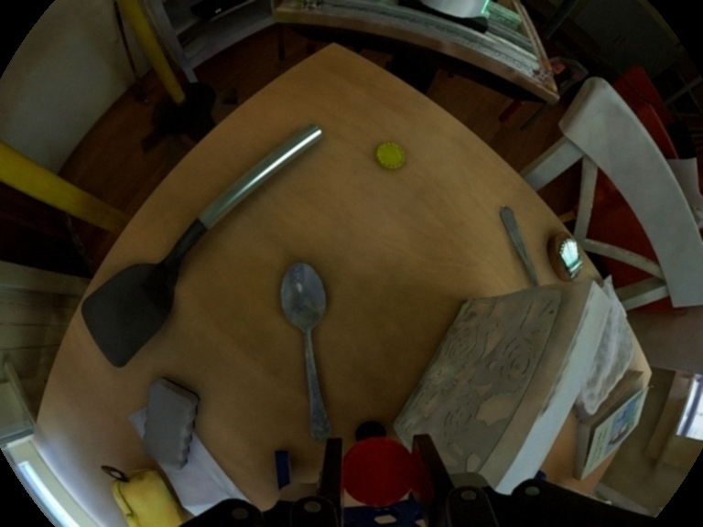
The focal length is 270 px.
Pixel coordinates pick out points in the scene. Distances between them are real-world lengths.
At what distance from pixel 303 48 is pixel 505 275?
62.46 inches

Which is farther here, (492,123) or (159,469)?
(492,123)

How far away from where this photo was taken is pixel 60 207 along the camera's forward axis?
1.108 feet

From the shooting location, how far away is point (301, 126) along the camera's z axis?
0.291 meters

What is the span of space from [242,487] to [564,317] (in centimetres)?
34.9

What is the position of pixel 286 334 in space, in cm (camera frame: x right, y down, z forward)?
(-6.3, 6.9, 25.5)

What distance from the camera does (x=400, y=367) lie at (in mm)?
261

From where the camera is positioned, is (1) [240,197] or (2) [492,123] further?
(2) [492,123]

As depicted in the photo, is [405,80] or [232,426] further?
[405,80]

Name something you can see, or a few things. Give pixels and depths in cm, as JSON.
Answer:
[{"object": "paperback book", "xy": [623, 400], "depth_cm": 25.4}, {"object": "chair", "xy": [632, 161], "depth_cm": 20.8}, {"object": "yellow banana", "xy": [140, 486], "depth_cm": 15.6}, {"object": "board wiper", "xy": [164, 446], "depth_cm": 19.9}, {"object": "white rectangular block", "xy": [481, 442], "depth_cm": 12.6}, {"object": "spatula", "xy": [142, 312], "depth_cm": 22.2}]

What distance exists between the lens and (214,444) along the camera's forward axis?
0.227m

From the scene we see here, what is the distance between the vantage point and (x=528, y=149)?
122.8cm

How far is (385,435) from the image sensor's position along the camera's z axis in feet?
0.792

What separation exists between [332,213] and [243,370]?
0.184 meters

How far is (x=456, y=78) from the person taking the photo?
125.5 centimetres

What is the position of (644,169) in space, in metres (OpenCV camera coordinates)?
(0.399, -0.127, 0.200)

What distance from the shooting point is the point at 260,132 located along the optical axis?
0.285 m

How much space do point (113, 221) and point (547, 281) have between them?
0.916 metres
